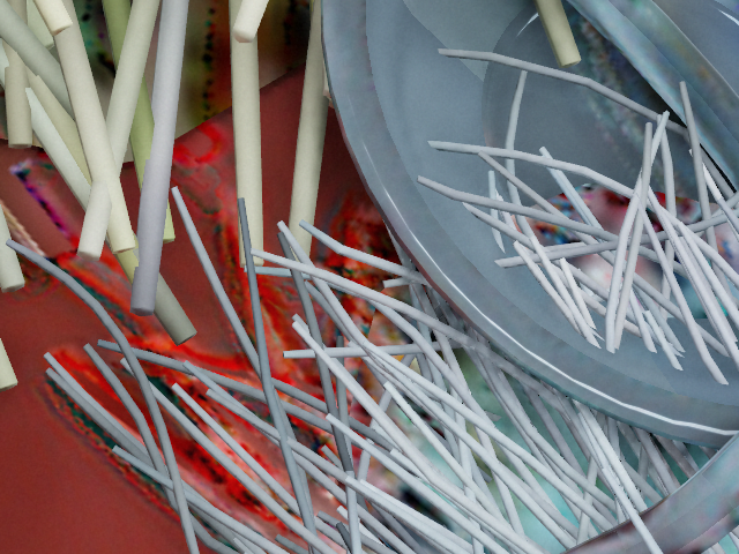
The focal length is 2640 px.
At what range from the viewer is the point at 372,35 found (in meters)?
0.535

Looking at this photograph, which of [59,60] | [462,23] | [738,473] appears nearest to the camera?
[738,473]

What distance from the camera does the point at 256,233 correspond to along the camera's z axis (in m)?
0.543

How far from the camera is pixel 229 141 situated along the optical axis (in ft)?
1.830

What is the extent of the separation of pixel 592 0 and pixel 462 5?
2.8 cm

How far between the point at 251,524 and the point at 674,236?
10.8 centimetres

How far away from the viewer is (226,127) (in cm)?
55.9

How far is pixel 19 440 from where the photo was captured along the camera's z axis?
51.7cm

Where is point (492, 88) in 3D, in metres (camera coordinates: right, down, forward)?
(0.027, -0.041, 0.578)

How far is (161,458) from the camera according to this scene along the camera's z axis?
508 millimetres

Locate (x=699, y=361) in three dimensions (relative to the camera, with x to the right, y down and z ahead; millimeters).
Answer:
(68, 18, 546)

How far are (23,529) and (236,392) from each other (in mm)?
53

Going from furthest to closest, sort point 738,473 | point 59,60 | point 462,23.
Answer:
point 462,23
point 59,60
point 738,473

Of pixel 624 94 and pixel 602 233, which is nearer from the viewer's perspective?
pixel 602 233

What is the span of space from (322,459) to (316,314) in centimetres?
4.3

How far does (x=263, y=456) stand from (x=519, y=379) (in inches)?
2.11

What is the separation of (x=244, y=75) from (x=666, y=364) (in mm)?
107

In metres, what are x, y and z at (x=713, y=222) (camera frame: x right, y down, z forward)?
(0.074, -0.012, 0.567)

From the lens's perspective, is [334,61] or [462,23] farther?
[462,23]

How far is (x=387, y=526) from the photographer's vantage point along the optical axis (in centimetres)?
52.9

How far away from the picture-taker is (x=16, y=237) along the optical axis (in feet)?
1.753

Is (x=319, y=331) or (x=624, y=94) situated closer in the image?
(x=319, y=331)

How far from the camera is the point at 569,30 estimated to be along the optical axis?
58.4 centimetres
